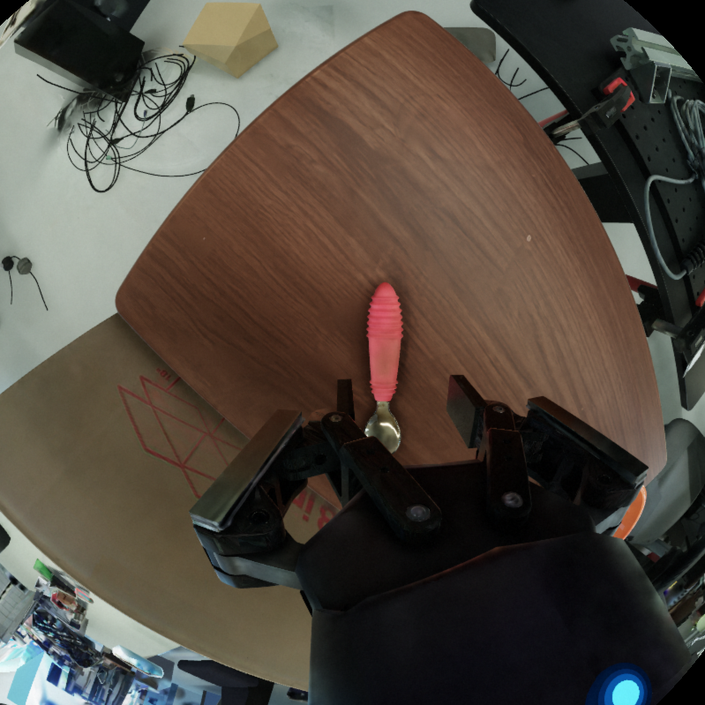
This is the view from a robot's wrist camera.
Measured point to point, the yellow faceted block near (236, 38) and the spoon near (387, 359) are 38.7 inches apart.
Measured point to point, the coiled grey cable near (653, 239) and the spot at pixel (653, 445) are 9.9 inches apart.
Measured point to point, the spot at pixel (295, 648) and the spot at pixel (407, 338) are 9.8 inches apart.
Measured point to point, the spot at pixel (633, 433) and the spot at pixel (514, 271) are 10.1 inches apart.
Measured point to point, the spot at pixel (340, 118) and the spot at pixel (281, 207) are 2.9 inches apart.
